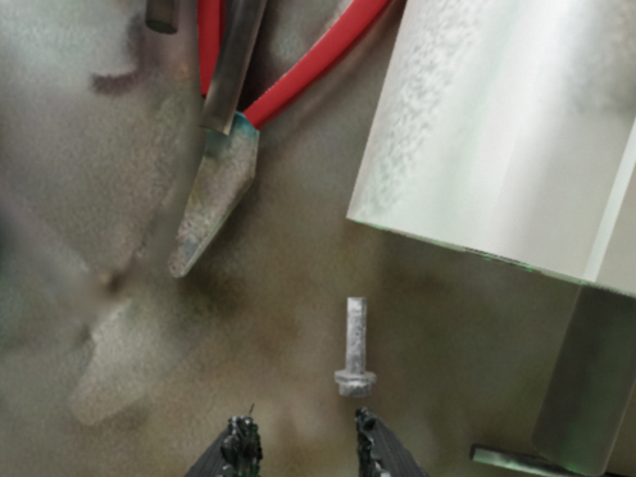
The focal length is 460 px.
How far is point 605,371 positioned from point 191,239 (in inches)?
4.29

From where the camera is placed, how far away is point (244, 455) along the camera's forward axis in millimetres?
81

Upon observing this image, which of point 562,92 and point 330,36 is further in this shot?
point 330,36

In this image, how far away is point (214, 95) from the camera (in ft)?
0.411

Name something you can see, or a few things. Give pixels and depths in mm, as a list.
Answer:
- long dark bolt (231, 58): 125 mm
- red handled pliers (221, 187): 133 mm
- short screw (355, 339): 135 mm

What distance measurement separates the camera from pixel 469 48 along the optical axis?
2.87 inches

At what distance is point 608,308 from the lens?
9.7 centimetres

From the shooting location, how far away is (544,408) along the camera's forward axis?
105 mm

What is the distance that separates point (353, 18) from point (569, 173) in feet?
0.294

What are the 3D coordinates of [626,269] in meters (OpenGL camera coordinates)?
(0.040, -0.004, -0.059)

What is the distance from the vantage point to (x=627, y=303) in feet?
0.313

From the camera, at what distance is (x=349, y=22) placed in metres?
0.129

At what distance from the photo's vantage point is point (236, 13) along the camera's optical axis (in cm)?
12.5

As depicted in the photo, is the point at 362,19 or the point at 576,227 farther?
the point at 362,19

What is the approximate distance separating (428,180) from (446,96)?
14mm

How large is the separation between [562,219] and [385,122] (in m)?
0.040

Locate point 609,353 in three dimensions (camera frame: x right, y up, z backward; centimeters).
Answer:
(6.2, -2.4, -9.6)

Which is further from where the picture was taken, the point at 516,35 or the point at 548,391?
the point at 548,391
